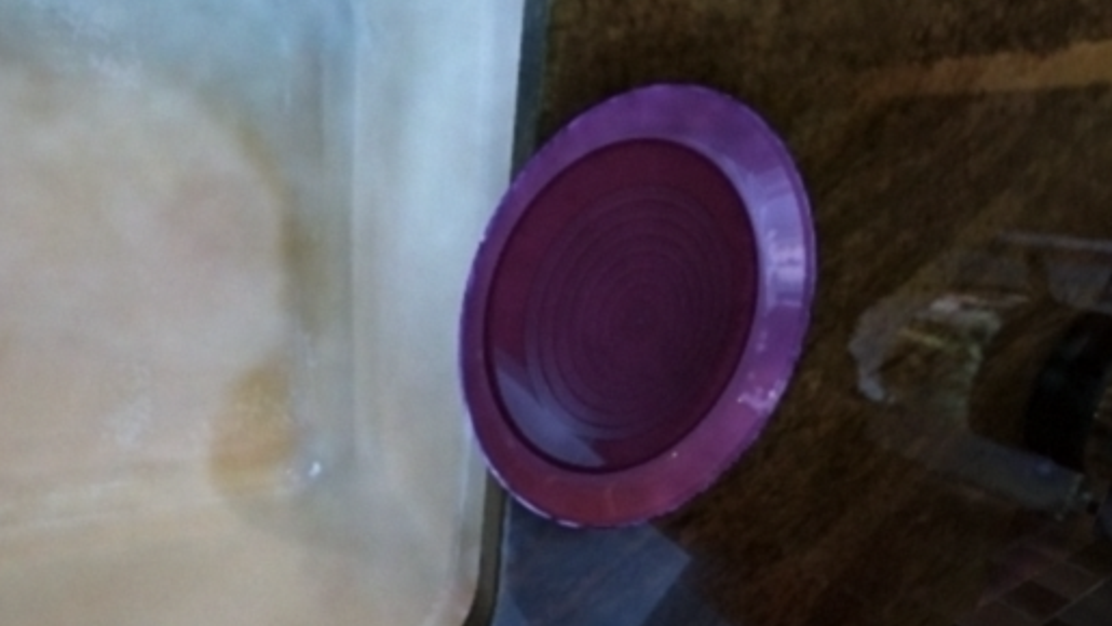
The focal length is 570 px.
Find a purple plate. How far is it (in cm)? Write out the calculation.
Pixel: (638, 296)
Edges: (551, 520), (722, 93)
Apparent span = sqrt((722 - 551)**2 + (520 - 93)**2) = 460 px
Real span ~ 18.7 cm
Depth = focal length * real span / apparent span = 570 * 18.7 / 460 = 23.2 cm
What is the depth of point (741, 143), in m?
0.244
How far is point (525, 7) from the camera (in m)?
0.210
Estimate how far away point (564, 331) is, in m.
0.238
